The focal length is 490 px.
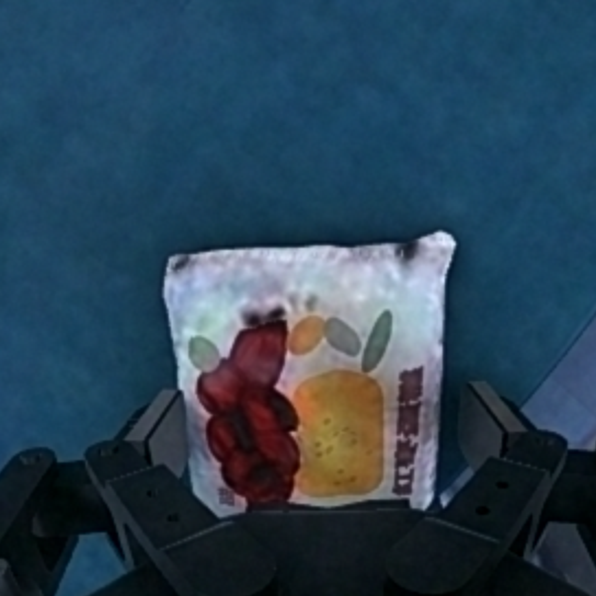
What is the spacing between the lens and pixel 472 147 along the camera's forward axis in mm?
143

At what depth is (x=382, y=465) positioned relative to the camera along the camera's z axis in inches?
5.46

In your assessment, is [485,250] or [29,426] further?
[29,426]

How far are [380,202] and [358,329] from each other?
0.04 meters

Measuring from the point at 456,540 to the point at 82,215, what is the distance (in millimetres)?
155

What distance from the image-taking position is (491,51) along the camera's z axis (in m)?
0.14

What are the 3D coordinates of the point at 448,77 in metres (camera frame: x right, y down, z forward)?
(0.047, -0.070, 0.138)

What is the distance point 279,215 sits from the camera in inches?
6.06

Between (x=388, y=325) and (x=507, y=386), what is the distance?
0.192 feet

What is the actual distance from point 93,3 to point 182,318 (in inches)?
4.69

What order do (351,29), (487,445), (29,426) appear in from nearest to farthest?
(487,445) → (351,29) → (29,426)

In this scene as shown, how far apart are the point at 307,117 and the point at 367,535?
0.12 m

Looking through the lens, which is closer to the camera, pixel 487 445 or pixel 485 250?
pixel 487 445

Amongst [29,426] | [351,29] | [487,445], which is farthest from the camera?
[29,426]

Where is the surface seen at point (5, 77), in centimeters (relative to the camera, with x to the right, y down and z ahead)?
(-11.3, -8.6, 15.1)

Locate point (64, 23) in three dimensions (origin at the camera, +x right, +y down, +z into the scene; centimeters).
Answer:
(-8.6, -10.1, 14.5)

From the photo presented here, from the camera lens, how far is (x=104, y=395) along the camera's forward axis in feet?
0.58

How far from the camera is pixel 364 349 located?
0.437 feet

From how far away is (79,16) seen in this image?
0.14 m

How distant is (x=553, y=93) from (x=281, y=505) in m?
0.15

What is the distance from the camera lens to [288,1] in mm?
138

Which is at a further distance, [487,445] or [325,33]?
[325,33]

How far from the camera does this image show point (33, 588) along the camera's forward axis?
66 mm
